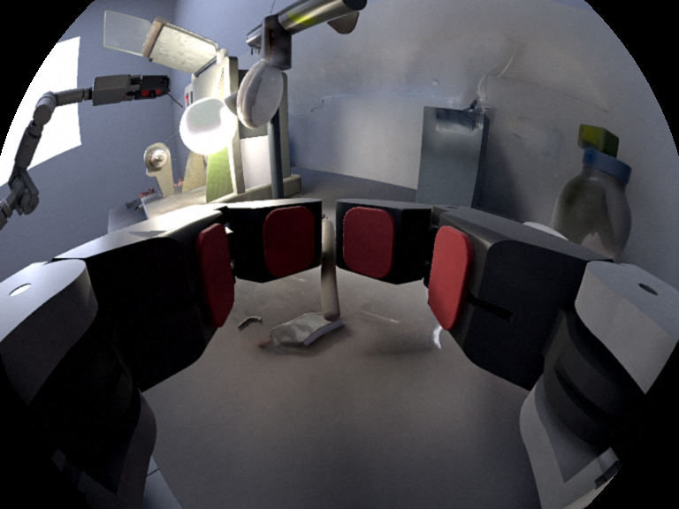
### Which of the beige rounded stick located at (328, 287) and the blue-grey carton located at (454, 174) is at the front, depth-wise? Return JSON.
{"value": "beige rounded stick"}

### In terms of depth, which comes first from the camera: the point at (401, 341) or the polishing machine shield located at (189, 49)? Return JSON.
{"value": "point at (401, 341)"}

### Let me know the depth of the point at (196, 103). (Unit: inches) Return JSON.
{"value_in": 9.9}

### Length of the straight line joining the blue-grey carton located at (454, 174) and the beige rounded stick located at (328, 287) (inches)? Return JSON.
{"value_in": 14.5}

